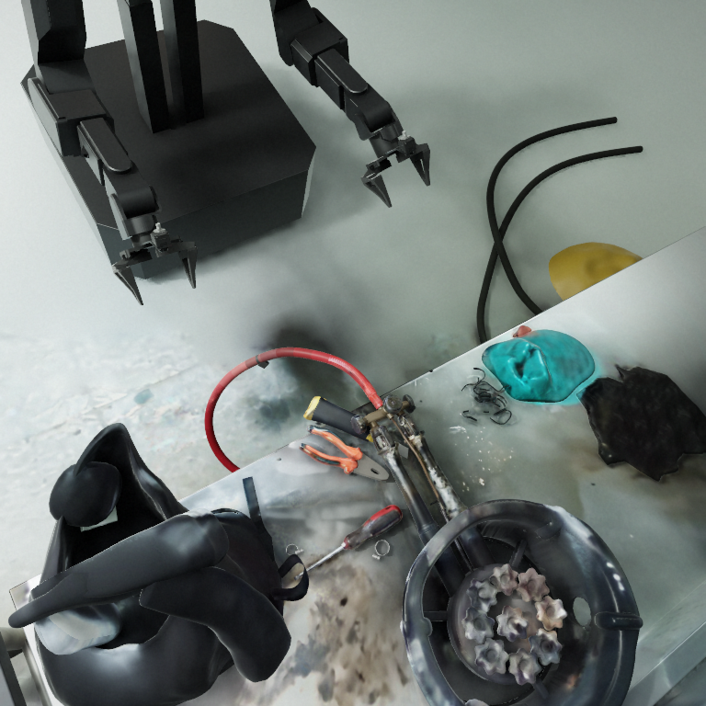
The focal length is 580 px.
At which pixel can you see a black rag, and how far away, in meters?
[628,433], 1.138 meters

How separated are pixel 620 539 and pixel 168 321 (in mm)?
1182

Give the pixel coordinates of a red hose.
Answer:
(220,455)

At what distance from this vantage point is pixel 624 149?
210.6cm

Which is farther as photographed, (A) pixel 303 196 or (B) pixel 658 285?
(A) pixel 303 196

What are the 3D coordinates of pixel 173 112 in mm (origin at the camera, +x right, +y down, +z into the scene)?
(-477, -638, 1541)

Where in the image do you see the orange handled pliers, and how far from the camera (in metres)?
[355, 457], 1.015 metres

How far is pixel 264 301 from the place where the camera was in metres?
1.631

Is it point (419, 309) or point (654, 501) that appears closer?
point (654, 501)

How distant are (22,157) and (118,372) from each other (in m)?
0.745

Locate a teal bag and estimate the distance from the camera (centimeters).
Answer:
[555,361], 116.6 centimeters

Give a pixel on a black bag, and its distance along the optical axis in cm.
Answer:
(145, 589), 55.9 cm

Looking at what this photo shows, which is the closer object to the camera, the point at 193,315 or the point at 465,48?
the point at 193,315

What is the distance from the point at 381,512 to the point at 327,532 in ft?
0.319

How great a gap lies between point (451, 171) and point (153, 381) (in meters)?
1.180

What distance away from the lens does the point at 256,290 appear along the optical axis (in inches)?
64.65

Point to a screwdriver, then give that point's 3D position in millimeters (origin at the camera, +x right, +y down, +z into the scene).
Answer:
(372,529), at (33, 294, 966)

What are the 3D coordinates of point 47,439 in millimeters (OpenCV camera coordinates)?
(-729, 207, 1386)

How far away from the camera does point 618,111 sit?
2220 mm

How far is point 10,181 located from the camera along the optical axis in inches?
64.92

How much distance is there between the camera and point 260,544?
935 mm

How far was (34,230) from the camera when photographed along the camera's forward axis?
1.601 m

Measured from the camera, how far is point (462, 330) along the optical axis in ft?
5.595
